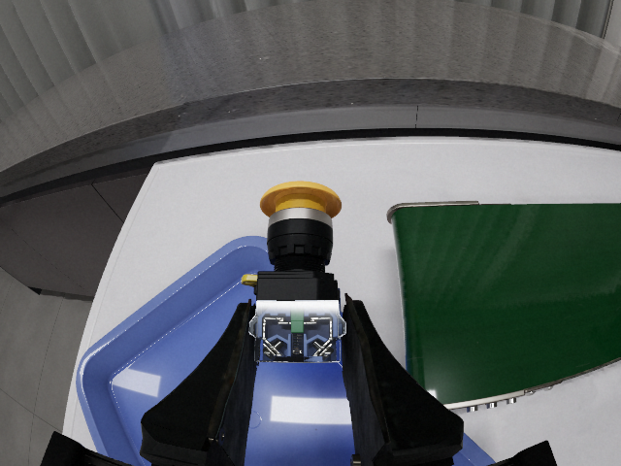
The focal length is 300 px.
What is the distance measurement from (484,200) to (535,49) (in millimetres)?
361

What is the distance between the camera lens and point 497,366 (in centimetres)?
14.2

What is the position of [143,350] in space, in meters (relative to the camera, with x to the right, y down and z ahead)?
(-0.165, 0.116, 0.246)

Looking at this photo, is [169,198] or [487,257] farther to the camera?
[169,198]

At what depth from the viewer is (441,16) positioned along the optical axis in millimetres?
470

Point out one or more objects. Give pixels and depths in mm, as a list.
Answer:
- push button [301,323]: 104 mm

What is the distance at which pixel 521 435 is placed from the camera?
0.521 ft

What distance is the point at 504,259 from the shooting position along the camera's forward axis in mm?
182

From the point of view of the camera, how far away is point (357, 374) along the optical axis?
93mm

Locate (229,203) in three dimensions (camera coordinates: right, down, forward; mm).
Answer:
(-98, -36, 349)

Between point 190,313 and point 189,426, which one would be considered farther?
point 190,313

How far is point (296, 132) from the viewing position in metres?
0.395

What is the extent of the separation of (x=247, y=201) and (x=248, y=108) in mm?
116

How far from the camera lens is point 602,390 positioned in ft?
0.502

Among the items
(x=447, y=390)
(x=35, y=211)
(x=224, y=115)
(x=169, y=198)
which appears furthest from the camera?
(x=35, y=211)

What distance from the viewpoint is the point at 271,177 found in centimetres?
36.5

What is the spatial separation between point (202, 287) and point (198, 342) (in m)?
0.051

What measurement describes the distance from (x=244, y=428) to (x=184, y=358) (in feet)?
0.605
